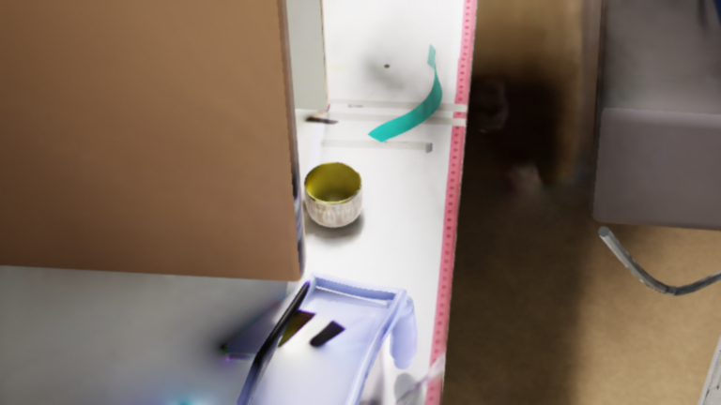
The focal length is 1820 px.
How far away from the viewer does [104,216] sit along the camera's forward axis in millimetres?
1579

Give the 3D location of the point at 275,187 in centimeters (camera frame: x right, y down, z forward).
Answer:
(-7.1, -1.3, 153.0)

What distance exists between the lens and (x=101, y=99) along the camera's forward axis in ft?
4.847

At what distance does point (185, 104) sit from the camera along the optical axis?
1.472 meters

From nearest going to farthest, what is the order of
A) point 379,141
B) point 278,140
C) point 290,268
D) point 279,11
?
point 279,11, point 278,140, point 290,268, point 379,141

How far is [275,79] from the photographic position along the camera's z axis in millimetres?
1441

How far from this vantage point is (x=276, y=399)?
4.685 ft

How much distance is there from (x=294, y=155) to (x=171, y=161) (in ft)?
0.339

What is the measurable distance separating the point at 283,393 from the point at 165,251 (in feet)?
0.757

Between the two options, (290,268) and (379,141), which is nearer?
(290,268)

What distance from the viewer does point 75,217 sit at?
158.4 centimetres

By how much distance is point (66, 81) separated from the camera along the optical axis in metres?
1.466

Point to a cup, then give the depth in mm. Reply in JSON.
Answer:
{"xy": [345, 188], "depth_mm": 1693}

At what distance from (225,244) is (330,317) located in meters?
0.151

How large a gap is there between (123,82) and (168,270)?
225 millimetres

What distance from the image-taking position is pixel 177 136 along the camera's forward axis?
4.917 feet

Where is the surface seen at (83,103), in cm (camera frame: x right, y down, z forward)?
(-22.6, -8.1, 148.3)
